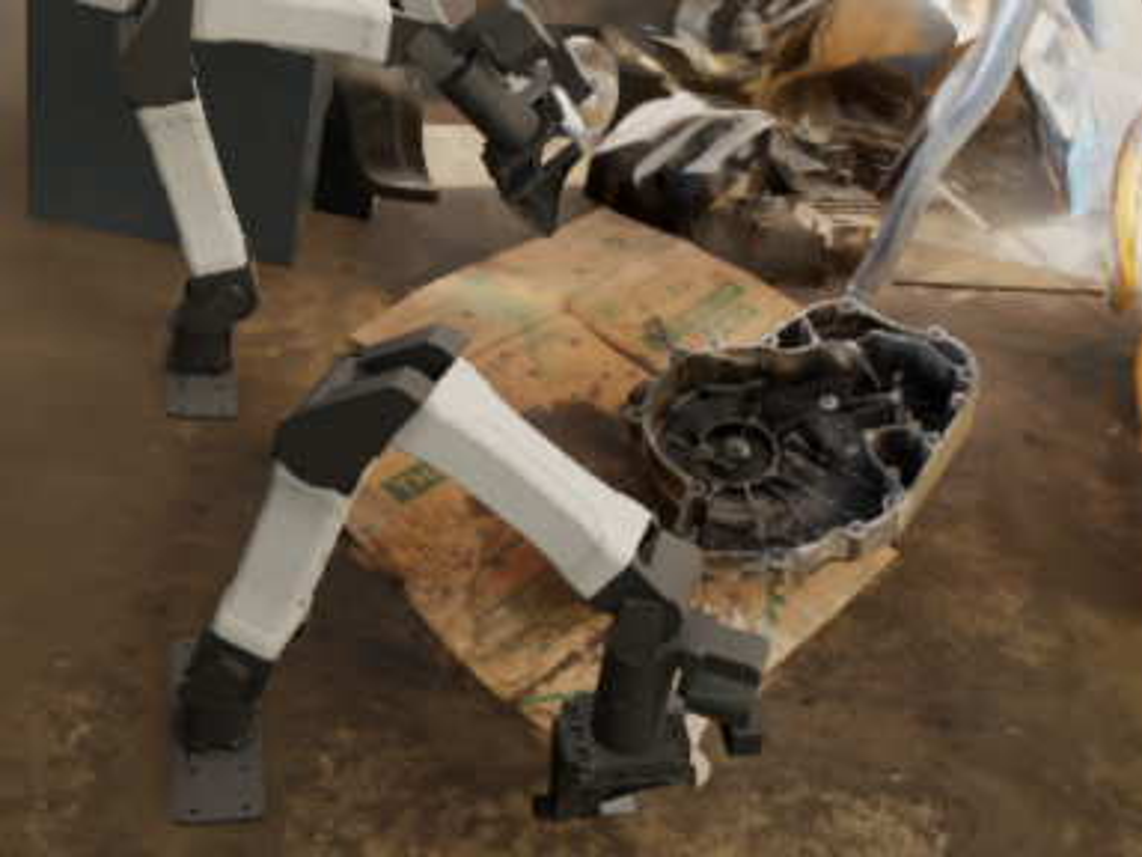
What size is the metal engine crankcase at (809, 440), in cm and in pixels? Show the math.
True size ≈ 37.5 cm
Endpoints: (660, 486), (978, 390)
Size in pixels = √((978 − 660)² + (486 − 390)²) = 332 px
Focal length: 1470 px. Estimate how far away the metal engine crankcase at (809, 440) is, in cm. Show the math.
Distance from the camera = focal length × true size ÷ size in pixels = 1470 × 37.5 ÷ 332 = 166.0 cm
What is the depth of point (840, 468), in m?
1.619
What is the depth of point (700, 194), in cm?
199.5
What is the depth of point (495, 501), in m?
1.030
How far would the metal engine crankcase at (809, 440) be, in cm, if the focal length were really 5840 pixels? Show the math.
Distance from the camera = focal length × true size ÷ size in pixels = 5840 × 37.5 ÷ 332 = 659.6 cm
